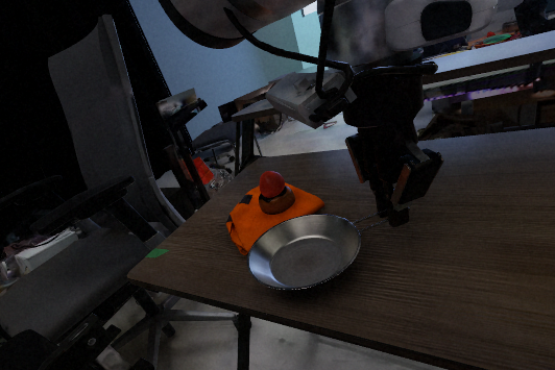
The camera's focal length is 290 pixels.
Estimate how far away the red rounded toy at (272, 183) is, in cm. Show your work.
True size ≈ 4.1 cm
Edge pixels: (272, 171), (272, 196)
Size in the image = 196 − 171 = 25 px
Distance = focal length × true size / size in the image = 290 × 4.1 / 25 = 47.6 cm
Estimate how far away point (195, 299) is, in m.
0.392
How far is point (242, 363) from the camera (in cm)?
77.5
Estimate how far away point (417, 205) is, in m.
0.401
